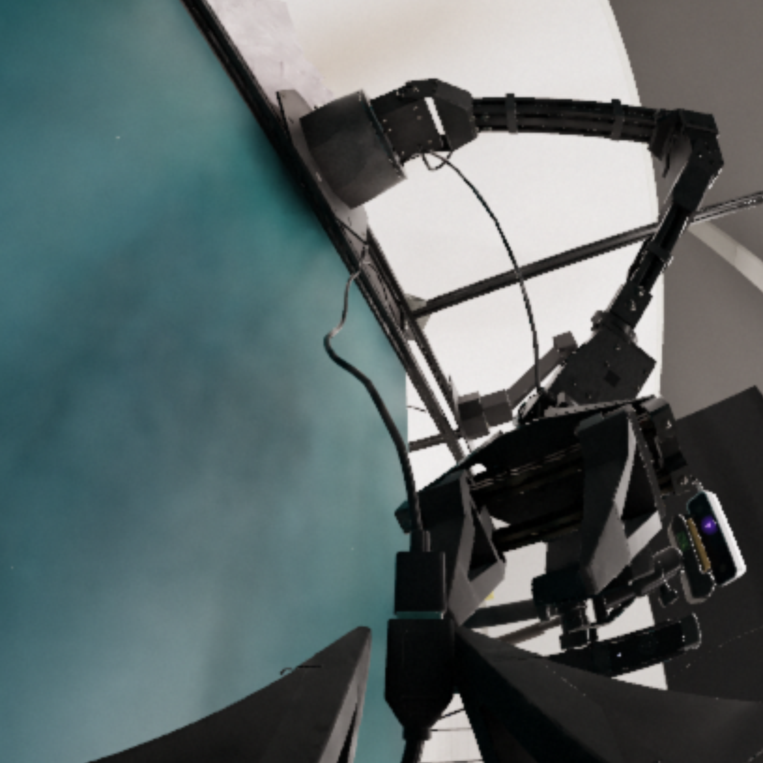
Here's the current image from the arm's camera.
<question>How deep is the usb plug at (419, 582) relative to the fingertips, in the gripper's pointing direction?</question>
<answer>0.5 inches.</answer>
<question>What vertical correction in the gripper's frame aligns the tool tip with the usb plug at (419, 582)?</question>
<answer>Up 0.5 inches.</answer>
